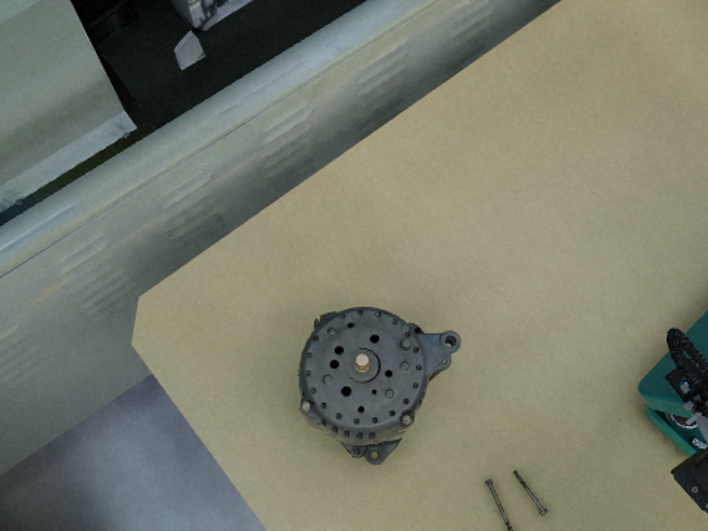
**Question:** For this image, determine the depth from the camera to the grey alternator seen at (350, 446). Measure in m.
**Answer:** 1.16 m

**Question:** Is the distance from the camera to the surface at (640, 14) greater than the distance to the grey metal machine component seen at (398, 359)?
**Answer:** yes

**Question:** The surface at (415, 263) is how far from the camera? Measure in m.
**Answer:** 1.28 m

